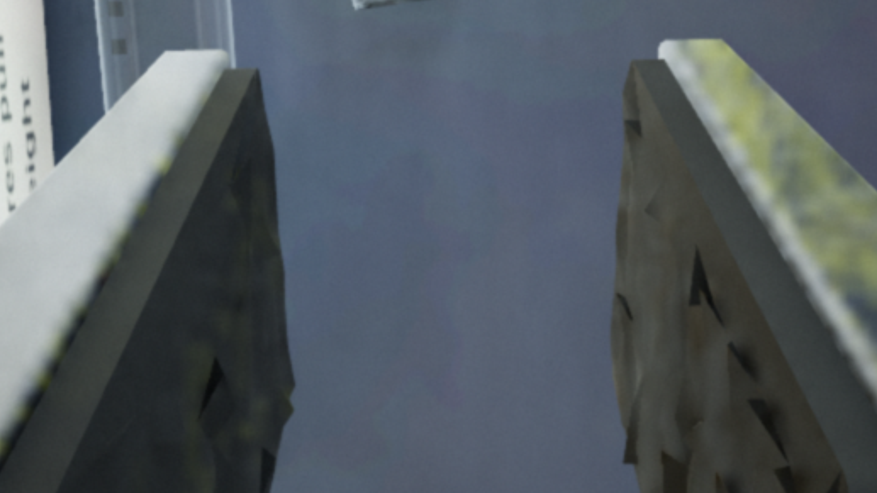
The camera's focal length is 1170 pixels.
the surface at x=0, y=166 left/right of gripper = Left
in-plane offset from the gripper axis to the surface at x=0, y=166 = Left 6.1 cm / down 2.6 cm
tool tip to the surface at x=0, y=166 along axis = 7.9 cm
